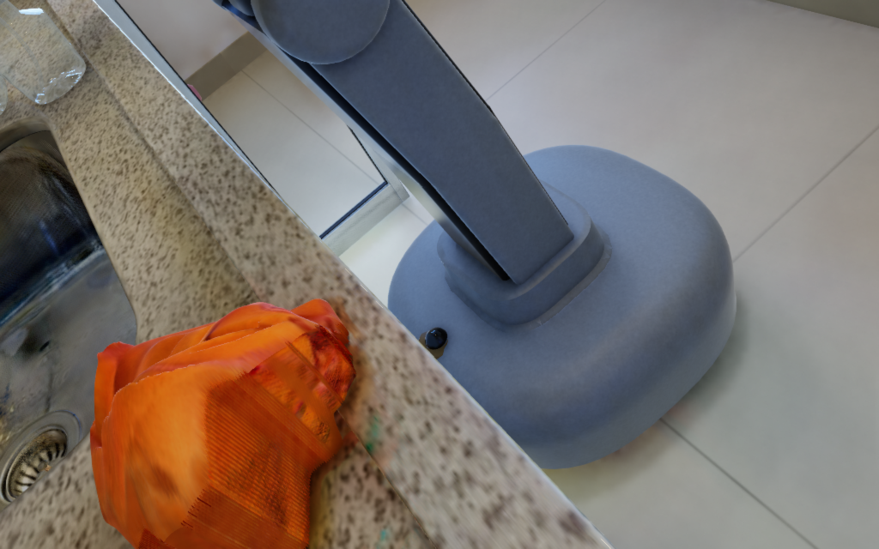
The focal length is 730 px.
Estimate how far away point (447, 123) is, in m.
0.908
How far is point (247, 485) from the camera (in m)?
0.303
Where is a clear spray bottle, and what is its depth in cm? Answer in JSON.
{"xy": [38, 55], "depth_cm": 78.7}
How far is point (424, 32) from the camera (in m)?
0.833
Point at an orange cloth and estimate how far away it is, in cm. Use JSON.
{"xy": [175, 468], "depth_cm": 28.6}
